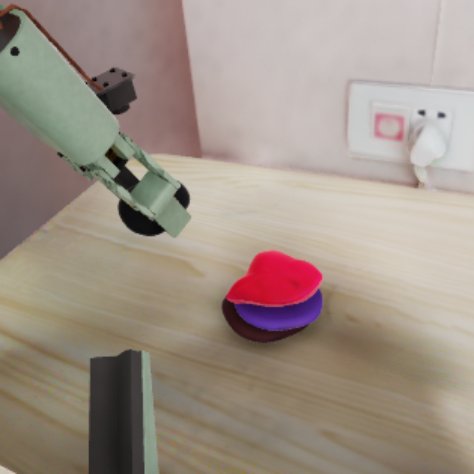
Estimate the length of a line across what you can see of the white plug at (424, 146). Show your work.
True size ≈ 3.6 cm
Edge pixels: (410, 161), (439, 132)
Size in pixels = sqrt((439 - 410)^2 + (161 - 132)^2) = 41 px
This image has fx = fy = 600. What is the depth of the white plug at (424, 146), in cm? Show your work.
Depth = focal length * true size / size in pixels = 600 * 3.6 / 41 = 52.7 cm
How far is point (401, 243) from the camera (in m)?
0.53
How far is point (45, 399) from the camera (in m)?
0.44
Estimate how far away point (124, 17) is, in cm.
79.2
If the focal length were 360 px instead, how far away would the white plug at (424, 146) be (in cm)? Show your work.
Depth = focal length * true size / size in pixels = 360 * 3.6 / 41 = 31.6 cm
